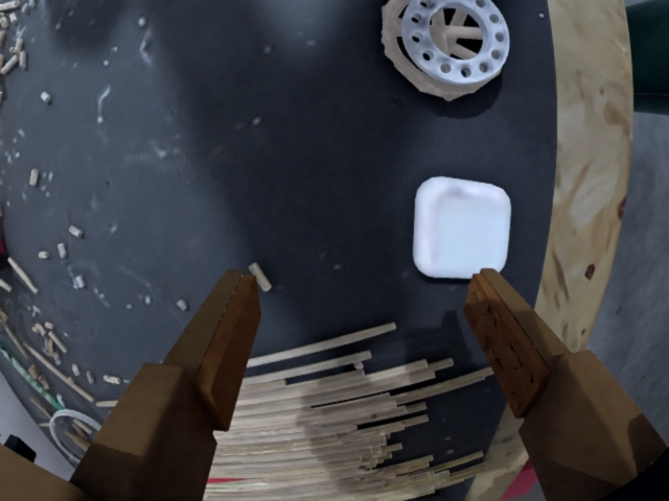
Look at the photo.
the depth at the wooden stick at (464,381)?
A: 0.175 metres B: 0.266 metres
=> A
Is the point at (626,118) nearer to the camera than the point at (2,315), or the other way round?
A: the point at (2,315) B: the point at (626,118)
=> B
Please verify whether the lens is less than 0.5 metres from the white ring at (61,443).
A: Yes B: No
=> A
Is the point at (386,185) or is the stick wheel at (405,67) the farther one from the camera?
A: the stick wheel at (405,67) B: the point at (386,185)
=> B
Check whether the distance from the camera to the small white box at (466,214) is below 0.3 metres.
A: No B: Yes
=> B
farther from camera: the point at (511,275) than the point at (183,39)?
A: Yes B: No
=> A
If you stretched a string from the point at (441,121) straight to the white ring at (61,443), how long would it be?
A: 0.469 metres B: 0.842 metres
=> A
